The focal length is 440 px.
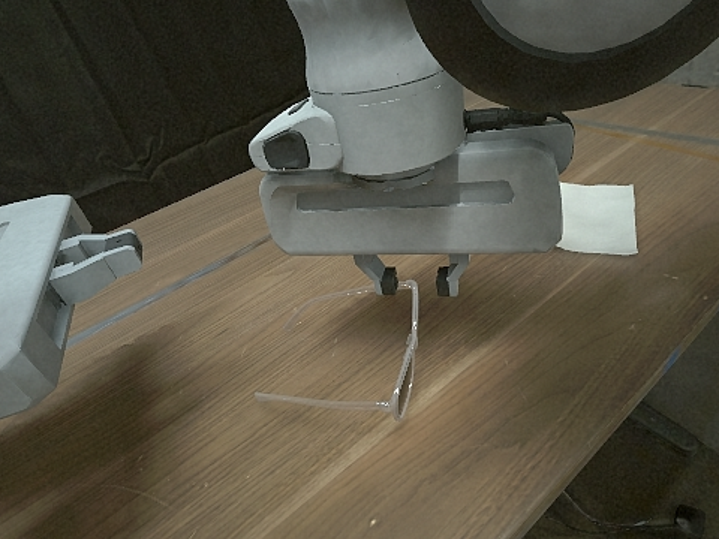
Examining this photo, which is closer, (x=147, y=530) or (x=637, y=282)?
(x=147, y=530)

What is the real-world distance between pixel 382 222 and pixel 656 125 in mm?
631

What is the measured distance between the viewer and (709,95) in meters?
0.74

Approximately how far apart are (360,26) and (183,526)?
0.35m

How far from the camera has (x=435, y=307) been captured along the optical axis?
0.45 m

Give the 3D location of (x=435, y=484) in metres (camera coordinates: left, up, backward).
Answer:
(-0.054, -0.152, -0.311)

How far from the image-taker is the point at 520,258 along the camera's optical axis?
49.2 centimetres

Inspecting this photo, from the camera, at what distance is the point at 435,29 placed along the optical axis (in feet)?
0.45

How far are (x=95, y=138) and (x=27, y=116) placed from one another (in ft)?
0.28

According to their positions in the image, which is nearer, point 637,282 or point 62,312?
point 62,312

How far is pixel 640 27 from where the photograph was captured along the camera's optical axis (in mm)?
110

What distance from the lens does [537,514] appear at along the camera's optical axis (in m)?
0.29

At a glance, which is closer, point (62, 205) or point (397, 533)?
point (397, 533)

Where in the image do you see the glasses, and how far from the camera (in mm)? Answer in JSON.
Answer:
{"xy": [402, 391], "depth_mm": 337}

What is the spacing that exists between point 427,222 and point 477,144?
0.06m

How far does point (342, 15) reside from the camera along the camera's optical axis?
8.01 inches

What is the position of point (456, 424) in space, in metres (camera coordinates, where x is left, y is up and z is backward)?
(-0.076, -0.121, -0.345)

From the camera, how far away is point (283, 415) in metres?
0.38
